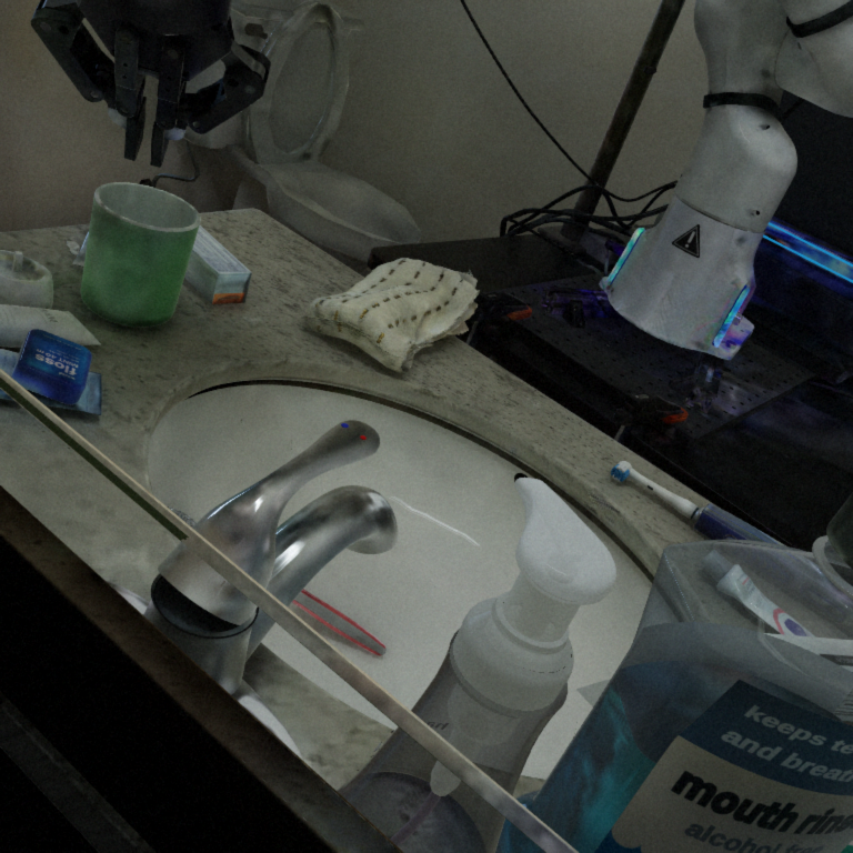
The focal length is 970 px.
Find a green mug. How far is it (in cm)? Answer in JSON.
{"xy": [137, 290], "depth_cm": 70.3}
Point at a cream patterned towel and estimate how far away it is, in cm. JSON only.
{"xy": [419, 308], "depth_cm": 84.6}
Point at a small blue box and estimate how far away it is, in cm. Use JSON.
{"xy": [62, 382], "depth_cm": 58.9}
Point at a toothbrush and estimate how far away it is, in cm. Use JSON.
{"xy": [338, 623], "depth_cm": 71.2}
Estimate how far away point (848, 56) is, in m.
0.904
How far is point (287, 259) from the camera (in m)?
0.931
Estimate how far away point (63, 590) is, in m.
0.381
